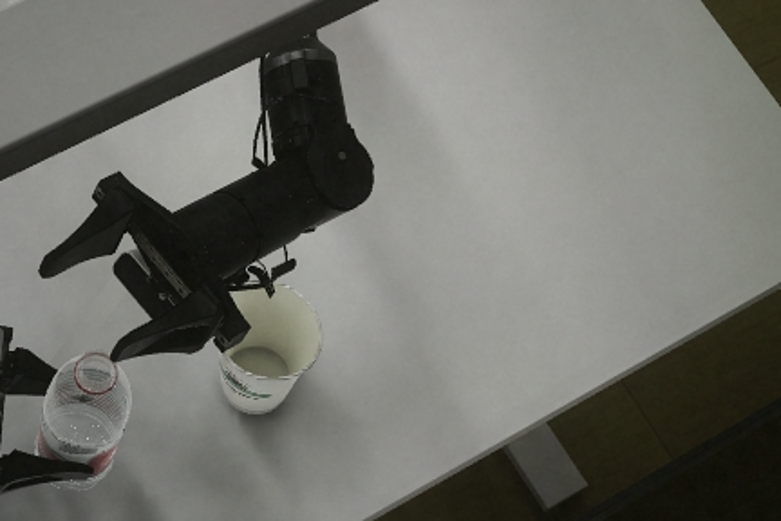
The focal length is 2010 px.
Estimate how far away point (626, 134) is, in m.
1.827
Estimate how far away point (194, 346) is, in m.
1.355
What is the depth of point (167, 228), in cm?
136.1
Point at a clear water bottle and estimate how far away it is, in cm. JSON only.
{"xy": [69, 435], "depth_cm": 147.1}
